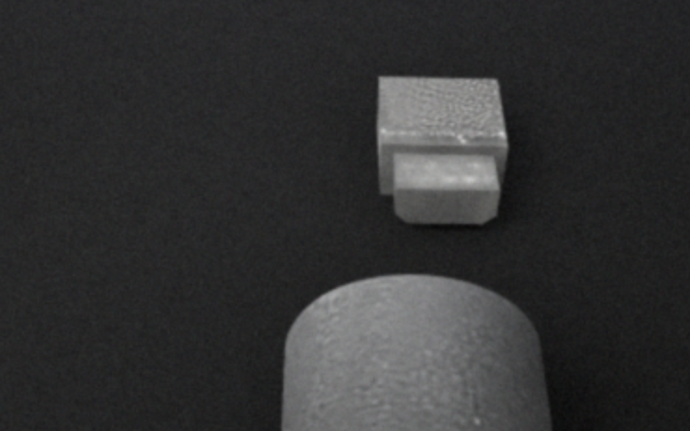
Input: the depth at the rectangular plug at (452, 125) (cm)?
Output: 18.9
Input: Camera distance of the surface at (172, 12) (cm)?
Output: 23.1
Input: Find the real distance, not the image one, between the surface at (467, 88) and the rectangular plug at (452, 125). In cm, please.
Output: 1.1
